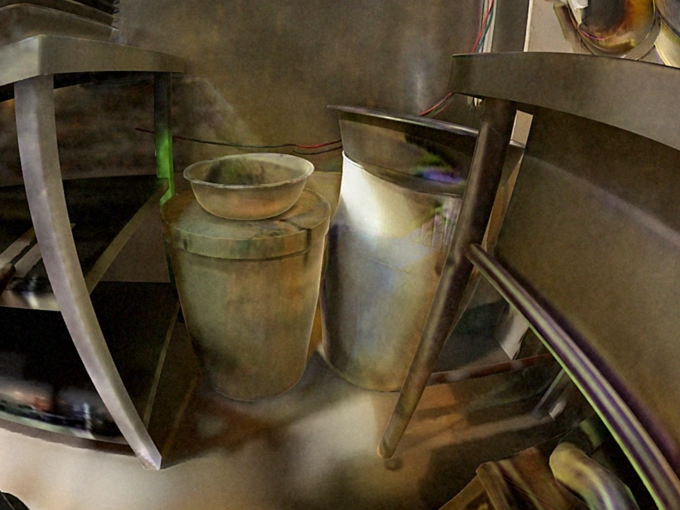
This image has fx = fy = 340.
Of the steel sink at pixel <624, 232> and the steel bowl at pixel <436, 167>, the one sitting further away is the steel bowl.
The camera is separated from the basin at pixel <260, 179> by 78cm.
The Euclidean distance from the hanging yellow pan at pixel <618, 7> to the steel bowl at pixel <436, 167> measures 65cm.
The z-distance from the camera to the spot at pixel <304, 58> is 80cm.
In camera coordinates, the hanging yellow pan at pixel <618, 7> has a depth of 44cm.
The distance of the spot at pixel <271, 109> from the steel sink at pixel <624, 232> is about 86cm.
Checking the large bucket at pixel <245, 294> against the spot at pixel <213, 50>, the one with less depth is the large bucket at pixel <245, 294>.
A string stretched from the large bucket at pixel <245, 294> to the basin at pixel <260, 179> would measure 30cm.
